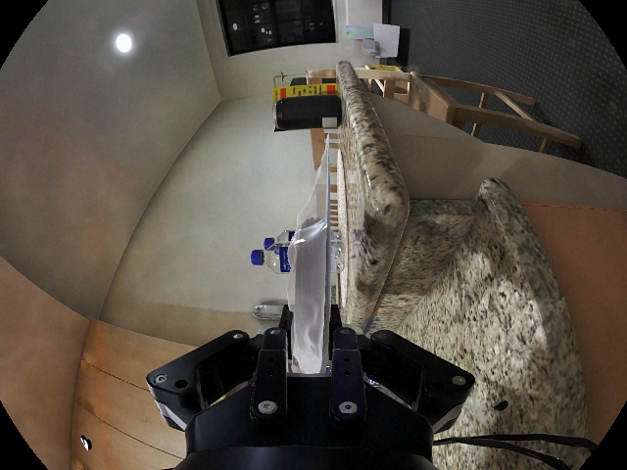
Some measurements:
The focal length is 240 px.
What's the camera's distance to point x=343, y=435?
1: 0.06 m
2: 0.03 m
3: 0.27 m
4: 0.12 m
1
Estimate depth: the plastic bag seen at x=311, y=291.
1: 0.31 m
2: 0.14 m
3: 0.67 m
2
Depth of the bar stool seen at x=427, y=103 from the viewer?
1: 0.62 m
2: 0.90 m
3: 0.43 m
1
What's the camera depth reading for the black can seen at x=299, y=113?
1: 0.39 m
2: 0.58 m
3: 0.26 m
1
